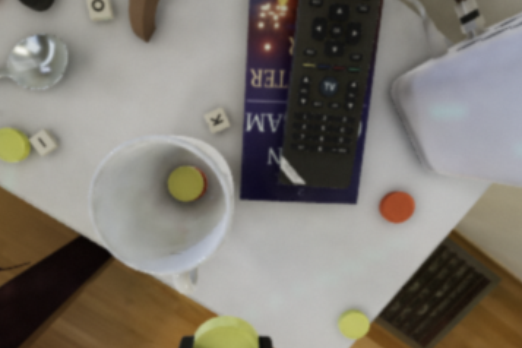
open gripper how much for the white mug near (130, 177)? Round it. 0.08m
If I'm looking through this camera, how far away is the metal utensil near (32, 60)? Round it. 0.21m
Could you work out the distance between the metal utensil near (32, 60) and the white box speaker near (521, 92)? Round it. 0.35m
